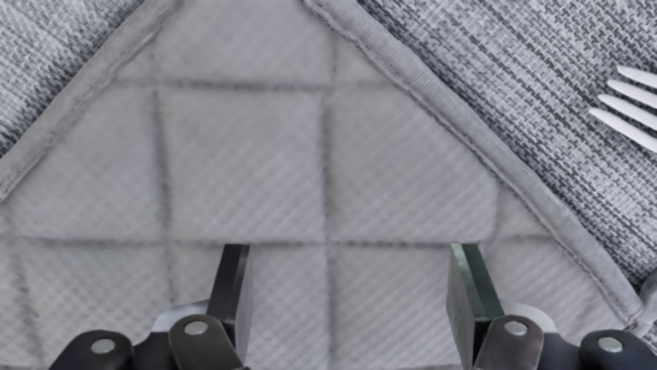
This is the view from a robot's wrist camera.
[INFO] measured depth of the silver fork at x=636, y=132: 24 centimetres
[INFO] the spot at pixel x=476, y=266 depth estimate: 19 centimetres
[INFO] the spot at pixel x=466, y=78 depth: 24 centimetres
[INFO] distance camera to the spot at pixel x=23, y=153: 24 centimetres
